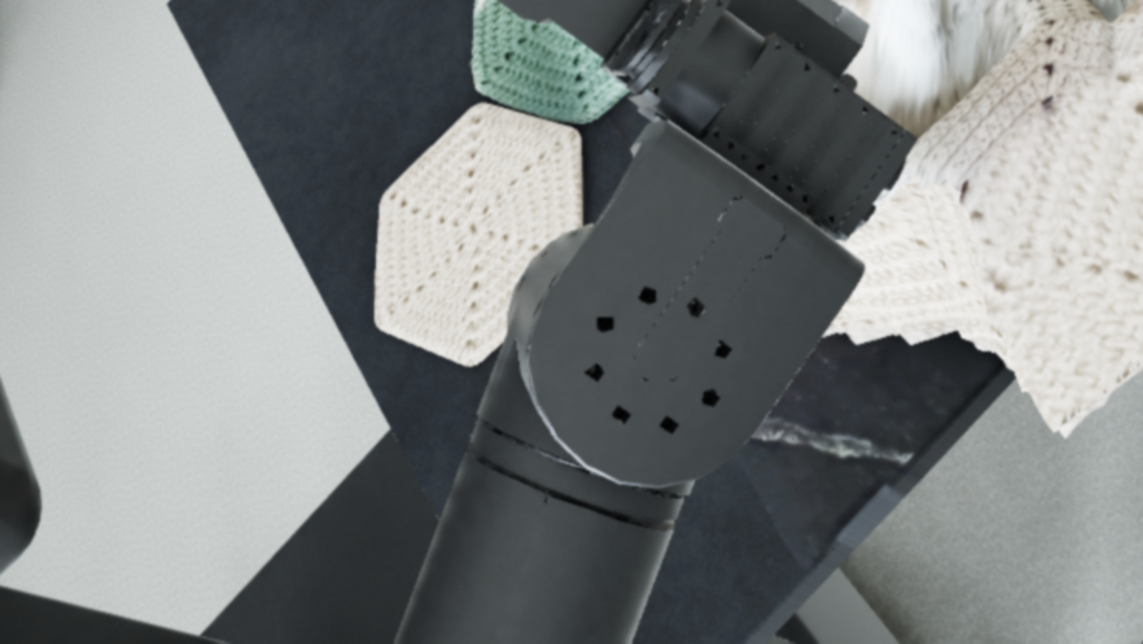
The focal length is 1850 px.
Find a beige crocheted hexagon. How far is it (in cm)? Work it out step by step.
Position in the image: (497, 157)
Edge pixels: (396, 336), (545, 119)
Span in pixels = √((545 - 396)² + (336 - 119)²) = 263 px
Real span ≈ 15.7 cm
Depth = focal length · real span / span in pixels = 1850 · 15.7 / 263 = 110.4 cm
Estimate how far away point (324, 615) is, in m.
1.636
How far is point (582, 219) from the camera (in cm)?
105.7
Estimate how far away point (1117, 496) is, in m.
1.592
